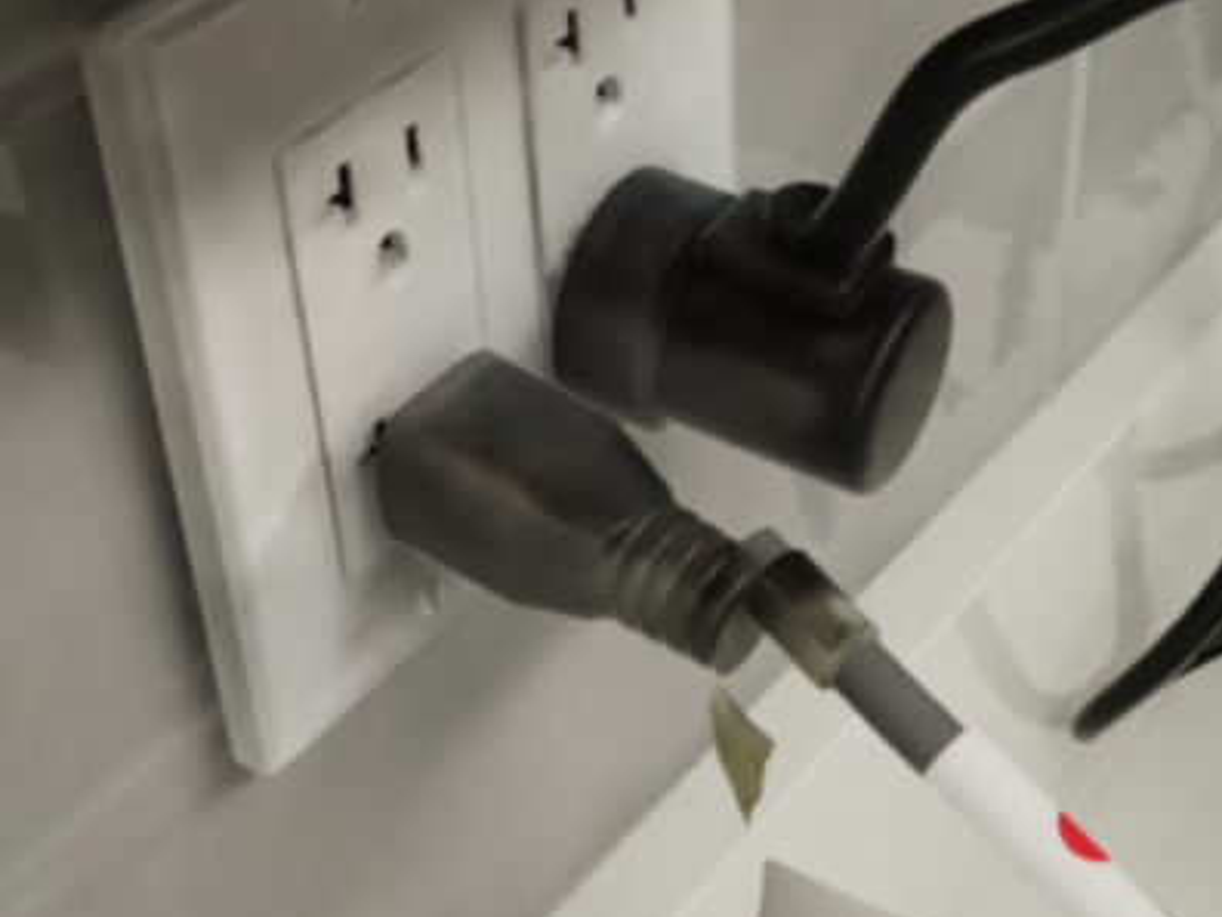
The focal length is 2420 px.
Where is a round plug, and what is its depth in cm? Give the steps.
Position in the image: (711, 316)
Edge pixels: (571, 259), (944, 372)
Apparent size = sqrt((944 - 571)^2 + (372 - 259)^2) = 390 px
Real size ≈ 5.6 cm
Distance from the camera = focal length * real size / apparent size = 2420 * 5.6 / 390 = 34.7 cm
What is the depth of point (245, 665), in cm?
31.8
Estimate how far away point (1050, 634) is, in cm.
57.3
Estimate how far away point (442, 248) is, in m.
0.32
